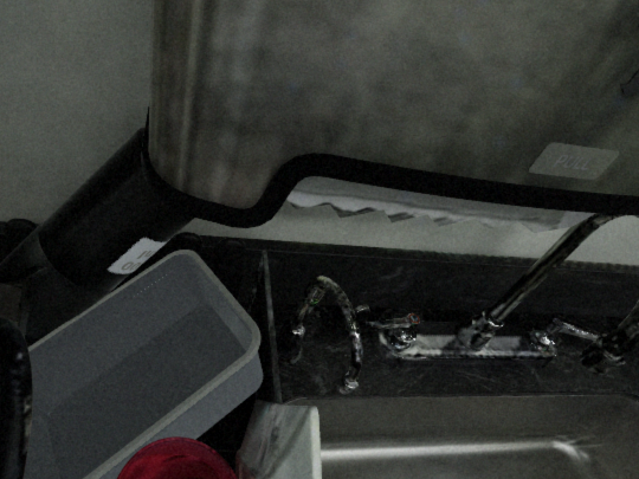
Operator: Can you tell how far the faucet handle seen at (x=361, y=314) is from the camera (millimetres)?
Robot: 467
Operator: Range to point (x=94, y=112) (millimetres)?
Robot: 344
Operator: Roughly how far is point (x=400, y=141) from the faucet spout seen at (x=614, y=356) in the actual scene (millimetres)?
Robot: 297
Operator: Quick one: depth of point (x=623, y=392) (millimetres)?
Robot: 644
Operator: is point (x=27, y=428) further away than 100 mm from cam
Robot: Yep.
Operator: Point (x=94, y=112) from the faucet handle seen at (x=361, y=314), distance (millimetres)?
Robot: 318
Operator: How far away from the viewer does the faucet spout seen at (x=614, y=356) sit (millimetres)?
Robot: 359
